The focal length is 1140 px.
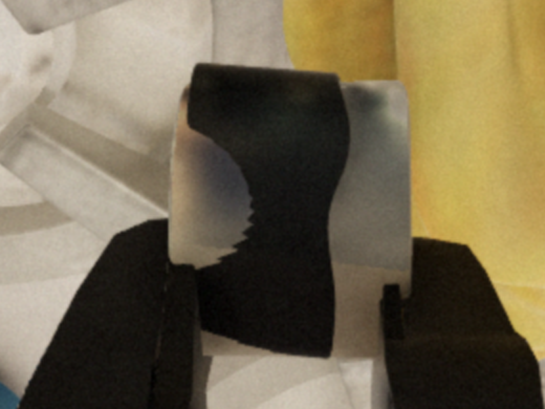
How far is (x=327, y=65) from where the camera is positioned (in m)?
0.176

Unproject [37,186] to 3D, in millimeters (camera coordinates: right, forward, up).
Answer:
(-42, 205, 3)

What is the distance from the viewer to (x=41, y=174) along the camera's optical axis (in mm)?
203

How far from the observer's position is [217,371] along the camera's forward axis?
263 millimetres

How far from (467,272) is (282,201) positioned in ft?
0.080

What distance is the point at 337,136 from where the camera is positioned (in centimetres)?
13.2

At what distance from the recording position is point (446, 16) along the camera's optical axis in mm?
167

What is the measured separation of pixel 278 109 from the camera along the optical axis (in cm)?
13.4

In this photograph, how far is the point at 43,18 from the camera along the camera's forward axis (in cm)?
18.2

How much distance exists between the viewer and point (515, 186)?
176 millimetres

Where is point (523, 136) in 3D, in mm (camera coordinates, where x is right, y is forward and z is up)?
(39, 174, 10)

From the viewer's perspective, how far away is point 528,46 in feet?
0.551

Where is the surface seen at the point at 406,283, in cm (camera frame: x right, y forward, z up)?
(1.5, 13.1, -0.9)
